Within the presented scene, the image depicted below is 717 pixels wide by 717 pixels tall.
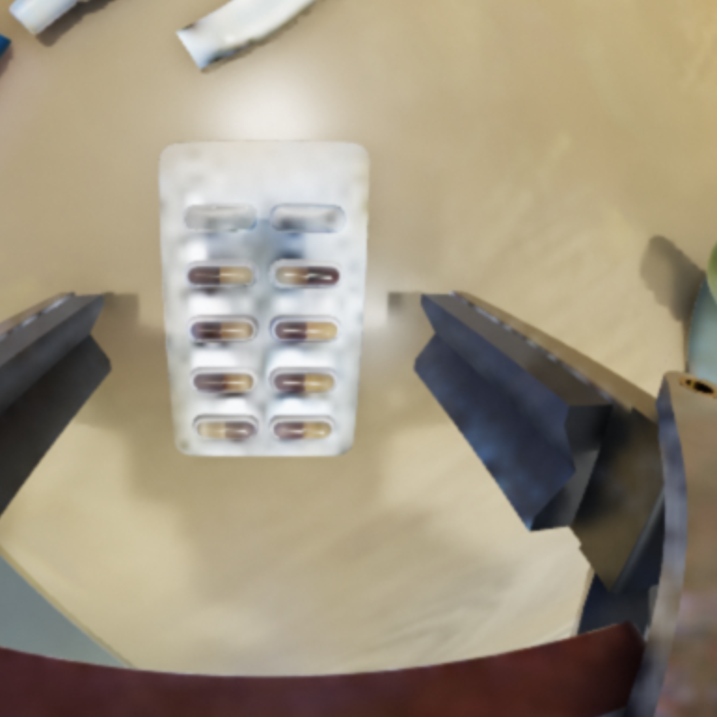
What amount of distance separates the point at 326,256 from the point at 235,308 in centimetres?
3.1

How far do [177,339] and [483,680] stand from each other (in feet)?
0.435

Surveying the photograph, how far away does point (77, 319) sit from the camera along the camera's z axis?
81mm

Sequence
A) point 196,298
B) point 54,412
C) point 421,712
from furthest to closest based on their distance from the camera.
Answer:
point 196,298 > point 54,412 > point 421,712

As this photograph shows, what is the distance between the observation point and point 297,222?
0.419ft

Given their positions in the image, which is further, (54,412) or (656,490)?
(54,412)

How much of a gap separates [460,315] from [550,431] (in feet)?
0.117

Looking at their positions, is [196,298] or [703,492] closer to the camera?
[703,492]

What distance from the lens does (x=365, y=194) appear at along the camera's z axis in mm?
131

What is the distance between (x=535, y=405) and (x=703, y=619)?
48 mm

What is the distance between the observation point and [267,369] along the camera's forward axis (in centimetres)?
14.3

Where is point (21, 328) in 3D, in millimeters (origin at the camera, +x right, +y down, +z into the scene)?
(-60, -6, 68)

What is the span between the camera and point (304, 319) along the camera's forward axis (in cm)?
13.7

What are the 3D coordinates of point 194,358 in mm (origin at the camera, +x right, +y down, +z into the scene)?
(-50, 0, 137)

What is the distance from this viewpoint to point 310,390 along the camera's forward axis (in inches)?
5.62

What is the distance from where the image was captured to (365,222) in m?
0.134

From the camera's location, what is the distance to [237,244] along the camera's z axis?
0.422ft
